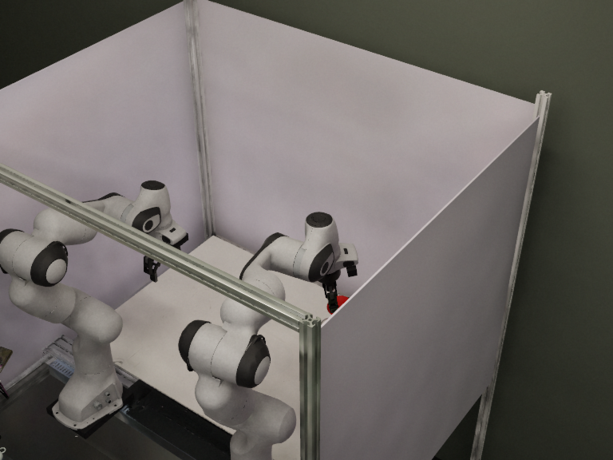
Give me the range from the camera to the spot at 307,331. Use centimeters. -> ~164 centimetres
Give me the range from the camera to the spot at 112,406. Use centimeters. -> ~275 centimetres
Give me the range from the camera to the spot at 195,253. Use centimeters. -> ~339 centimetres
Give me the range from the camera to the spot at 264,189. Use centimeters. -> ~324 centimetres
